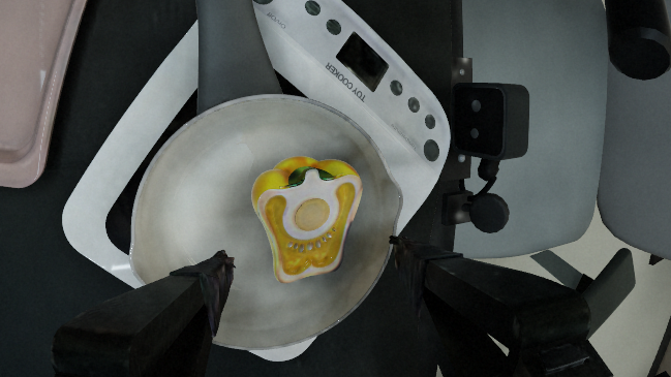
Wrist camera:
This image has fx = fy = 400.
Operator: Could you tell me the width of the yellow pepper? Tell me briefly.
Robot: The yellow pepper is approximately 4.5 centimeters in width.
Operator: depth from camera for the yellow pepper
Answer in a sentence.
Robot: The image puts the yellow pepper at a depth of 16.3 centimeters.
